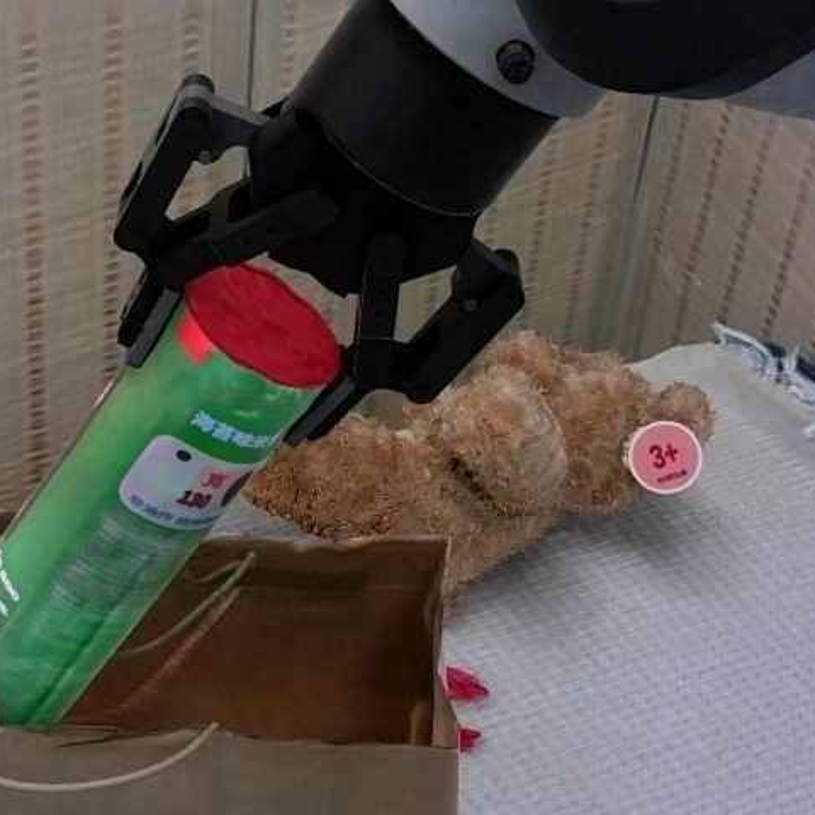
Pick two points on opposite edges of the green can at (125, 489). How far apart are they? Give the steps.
Actual span ≈ 6.2 cm
Edge pixels: (66, 443), (196, 546)
Span in pixels = √((196 − 66)² + (546 − 443)²) = 166 px
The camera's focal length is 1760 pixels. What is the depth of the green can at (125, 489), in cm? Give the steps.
Distance from the camera = focal length × actual span ÷ span in pixels = 1760 × 6.2 ÷ 166 = 65.7 cm
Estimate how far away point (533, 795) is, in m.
1.046
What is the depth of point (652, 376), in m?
1.414
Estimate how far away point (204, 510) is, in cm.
63.8
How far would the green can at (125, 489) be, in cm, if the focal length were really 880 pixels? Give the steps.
Distance from the camera = focal length × actual span ÷ span in pixels = 880 × 6.2 ÷ 166 = 32.9 cm
